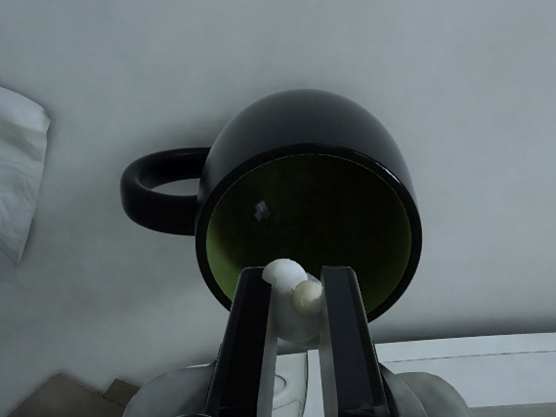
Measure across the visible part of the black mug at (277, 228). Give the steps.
Actual size ≈ 9.0 cm
Edges: (199, 267), (407, 165)
Size in the image = √((407 - 199)² + (267 - 165)²) = 232 px
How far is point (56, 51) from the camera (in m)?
0.211
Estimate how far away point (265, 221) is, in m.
0.239
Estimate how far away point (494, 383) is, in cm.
25.4
